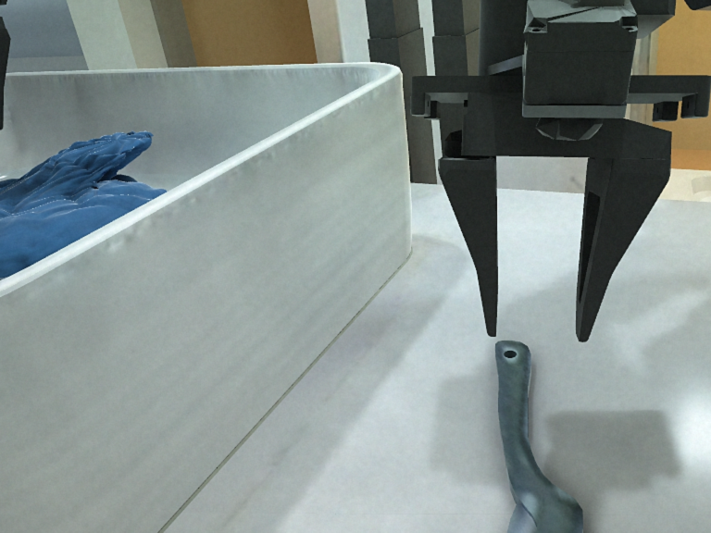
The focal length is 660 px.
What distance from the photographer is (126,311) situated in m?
0.255

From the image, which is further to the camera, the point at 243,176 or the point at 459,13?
the point at 459,13

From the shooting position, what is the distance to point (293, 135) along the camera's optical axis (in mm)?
336

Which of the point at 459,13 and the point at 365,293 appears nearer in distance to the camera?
the point at 365,293

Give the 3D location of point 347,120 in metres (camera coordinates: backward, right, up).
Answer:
(-0.380, -0.004, 0.084)

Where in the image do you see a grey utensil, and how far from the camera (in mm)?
(535, 506), 265 mm

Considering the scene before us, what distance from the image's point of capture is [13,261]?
44.4cm

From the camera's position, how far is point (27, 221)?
1.507ft

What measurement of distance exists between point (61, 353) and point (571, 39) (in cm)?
19.1

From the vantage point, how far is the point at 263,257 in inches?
12.86

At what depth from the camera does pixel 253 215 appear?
31.5 centimetres

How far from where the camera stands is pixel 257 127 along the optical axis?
21.15 inches

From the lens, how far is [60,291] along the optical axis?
0.752 feet

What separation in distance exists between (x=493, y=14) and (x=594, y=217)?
94 mm

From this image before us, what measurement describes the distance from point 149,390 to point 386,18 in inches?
27.19

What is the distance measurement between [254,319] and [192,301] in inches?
1.84

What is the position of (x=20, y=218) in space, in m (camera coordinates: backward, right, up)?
(-0.463, -0.228, 0.033)

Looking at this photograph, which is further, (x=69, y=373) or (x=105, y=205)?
(x=105, y=205)
